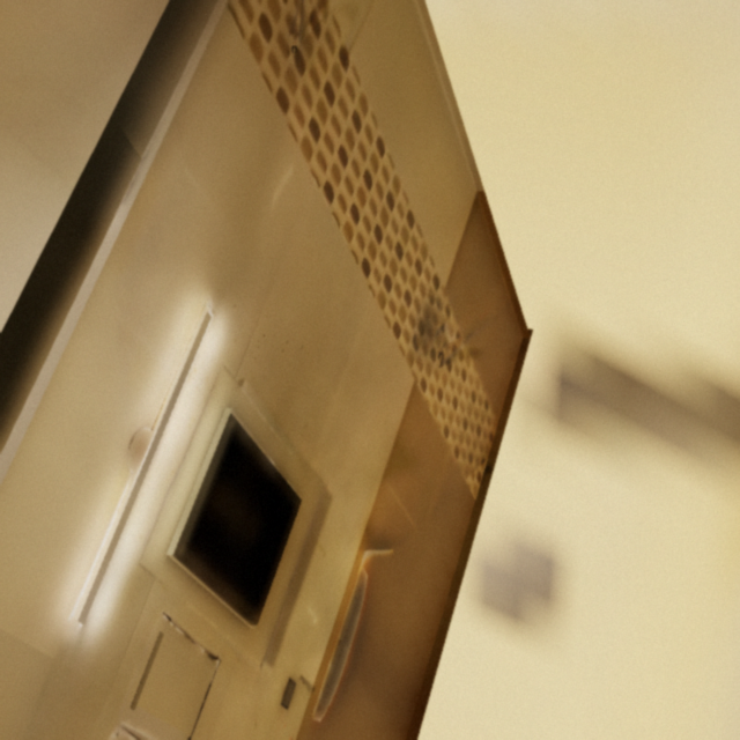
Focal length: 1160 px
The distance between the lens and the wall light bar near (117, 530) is 6.5 ft.
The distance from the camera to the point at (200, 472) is 7.3 ft.
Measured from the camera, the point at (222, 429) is 7.4 ft away.
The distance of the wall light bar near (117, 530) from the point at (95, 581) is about 0.3 ft.
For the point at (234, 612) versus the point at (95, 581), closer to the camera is the point at (95, 581).
